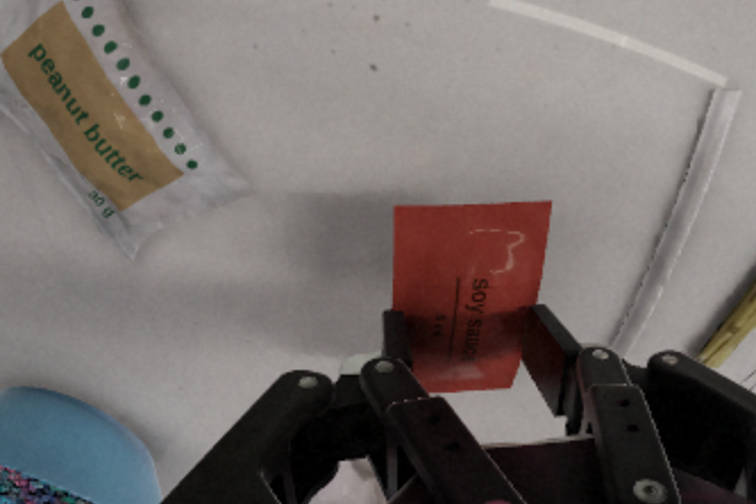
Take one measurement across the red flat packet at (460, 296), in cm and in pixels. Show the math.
Actual span ≈ 4.7 cm
Edge pixels: (393, 296), (538, 296)
Span in the image = 538 - 393 = 145 px
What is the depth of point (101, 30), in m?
0.13
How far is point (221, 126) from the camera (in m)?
0.16
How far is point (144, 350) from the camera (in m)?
0.23
